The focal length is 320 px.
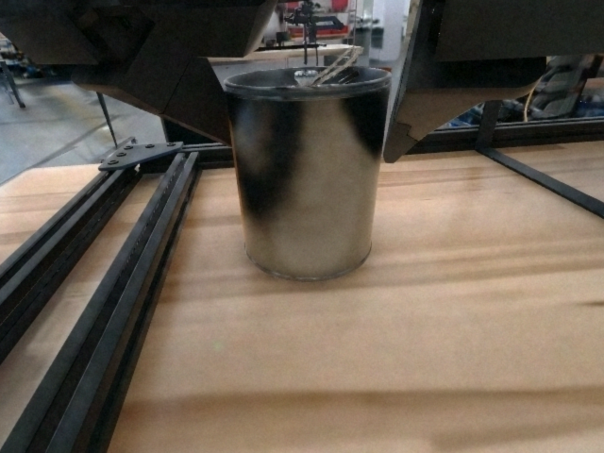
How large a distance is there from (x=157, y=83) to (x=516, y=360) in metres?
0.175

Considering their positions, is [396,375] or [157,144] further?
[157,144]

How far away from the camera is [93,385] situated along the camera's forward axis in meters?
0.093

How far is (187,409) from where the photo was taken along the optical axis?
0.107 meters

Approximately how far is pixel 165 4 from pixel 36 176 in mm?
320

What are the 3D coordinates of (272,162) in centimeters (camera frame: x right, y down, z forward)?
(-1.3, -2.7, 13.2)

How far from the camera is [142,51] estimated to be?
0.374 feet

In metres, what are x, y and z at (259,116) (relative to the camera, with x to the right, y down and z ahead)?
(-0.017, -0.043, 0.124)

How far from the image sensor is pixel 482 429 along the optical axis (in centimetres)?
10.4

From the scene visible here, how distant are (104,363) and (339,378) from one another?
8.2 centimetres

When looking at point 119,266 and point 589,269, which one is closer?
point 119,266

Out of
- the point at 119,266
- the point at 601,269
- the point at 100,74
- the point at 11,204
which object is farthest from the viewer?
the point at 11,204

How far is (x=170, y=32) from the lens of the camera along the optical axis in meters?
0.080

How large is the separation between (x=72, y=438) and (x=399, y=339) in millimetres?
115

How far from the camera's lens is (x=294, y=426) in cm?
10.4

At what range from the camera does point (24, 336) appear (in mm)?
133

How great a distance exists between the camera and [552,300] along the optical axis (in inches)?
6.00
